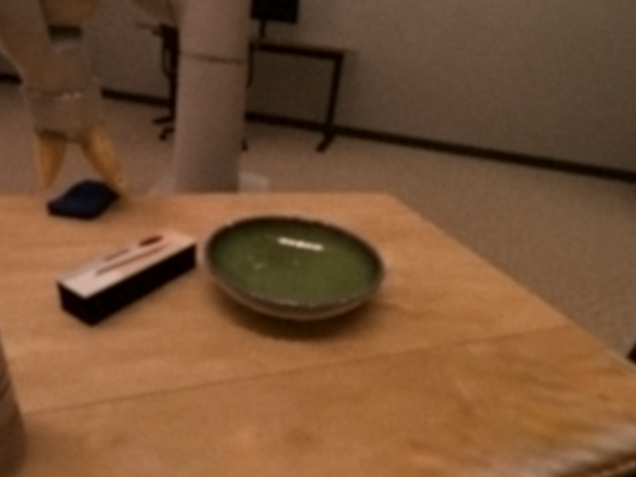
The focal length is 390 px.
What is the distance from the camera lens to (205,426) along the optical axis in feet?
0.940

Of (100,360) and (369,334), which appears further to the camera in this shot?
(369,334)

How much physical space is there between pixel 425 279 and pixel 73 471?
0.440 meters

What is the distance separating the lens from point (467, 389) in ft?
1.207

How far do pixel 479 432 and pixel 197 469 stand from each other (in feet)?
0.735

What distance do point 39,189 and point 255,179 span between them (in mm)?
1115

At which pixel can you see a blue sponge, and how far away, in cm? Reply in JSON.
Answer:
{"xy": [76, 205], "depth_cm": 54.0}

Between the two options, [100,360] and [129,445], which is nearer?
[129,445]

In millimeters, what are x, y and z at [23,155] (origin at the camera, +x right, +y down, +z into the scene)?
(-1657, -466, 2066)

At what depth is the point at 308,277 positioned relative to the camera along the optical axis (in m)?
0.486

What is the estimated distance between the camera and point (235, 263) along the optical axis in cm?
47.3

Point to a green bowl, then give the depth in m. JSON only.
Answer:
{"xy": [242, 252], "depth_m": 0.494}

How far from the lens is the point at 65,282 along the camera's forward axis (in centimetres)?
35.0

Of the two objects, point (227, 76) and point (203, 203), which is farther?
point (227, 76)

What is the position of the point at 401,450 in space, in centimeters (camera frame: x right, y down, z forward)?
(6.3, 16.1, 29.8)

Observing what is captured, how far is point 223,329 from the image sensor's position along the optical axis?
38.6 cm

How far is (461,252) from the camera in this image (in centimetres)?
63.9

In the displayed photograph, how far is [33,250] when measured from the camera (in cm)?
45.9

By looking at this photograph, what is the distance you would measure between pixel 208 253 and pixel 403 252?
0.313 metres
